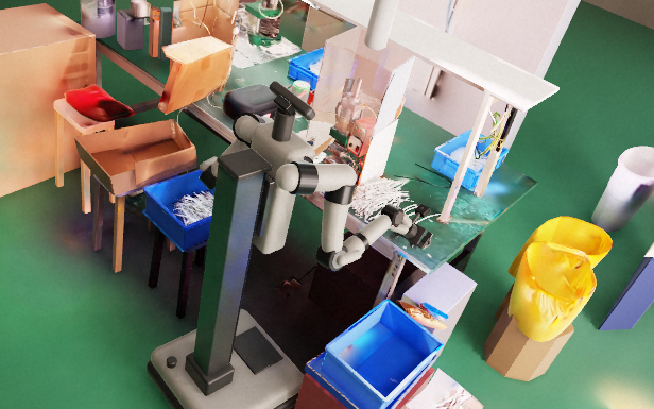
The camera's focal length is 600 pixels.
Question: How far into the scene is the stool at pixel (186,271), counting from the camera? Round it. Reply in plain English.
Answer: Looks like 9 ft.

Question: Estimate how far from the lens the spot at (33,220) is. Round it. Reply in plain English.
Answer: Close to 10 ft.

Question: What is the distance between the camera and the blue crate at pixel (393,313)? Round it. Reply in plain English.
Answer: 8 ft from the camera.

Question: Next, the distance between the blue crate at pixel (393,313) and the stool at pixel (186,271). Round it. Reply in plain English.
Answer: Best guess: 3 ft.

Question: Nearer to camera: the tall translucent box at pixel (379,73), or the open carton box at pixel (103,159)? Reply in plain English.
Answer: Looks like the tall translucent box.

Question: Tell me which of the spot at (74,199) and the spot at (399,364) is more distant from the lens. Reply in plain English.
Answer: The farther one is the spot at (74,199).

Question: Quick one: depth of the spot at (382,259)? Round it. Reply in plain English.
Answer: That's 10 ft.

